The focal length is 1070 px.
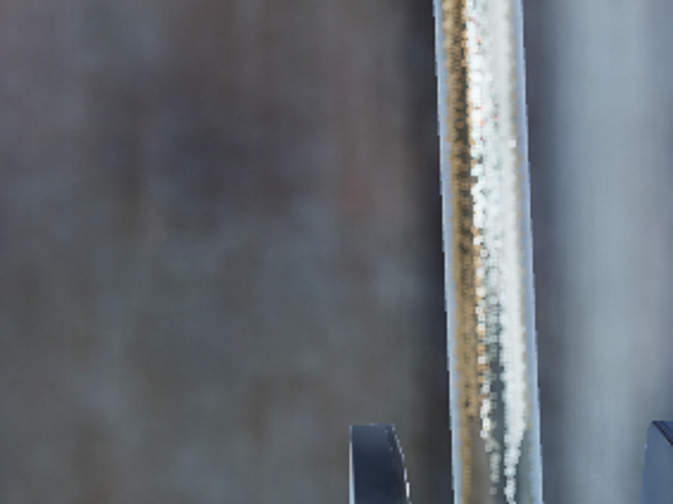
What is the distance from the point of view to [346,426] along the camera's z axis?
21.7 cm

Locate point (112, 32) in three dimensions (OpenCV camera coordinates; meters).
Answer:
(-0.054, -0.052, 0.261)

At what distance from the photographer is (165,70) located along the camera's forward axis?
0.251 metres

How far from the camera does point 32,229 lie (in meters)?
0.271

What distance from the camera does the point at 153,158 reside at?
25.1cm

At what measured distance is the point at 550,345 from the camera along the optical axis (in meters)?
0.195

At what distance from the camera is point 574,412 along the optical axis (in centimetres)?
19.2

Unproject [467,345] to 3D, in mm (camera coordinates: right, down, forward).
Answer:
(20, 15, 166)

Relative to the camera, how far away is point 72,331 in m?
0.261

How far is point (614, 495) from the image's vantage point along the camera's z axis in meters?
0.186

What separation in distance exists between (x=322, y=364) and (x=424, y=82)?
0.060m

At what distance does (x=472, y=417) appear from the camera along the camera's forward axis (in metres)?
0.164

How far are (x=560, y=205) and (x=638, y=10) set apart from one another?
3.6cm

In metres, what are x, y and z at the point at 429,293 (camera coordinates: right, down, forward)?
(0.018, 0.008, 0.209)

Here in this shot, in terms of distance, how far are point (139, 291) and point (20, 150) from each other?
0.056 meters
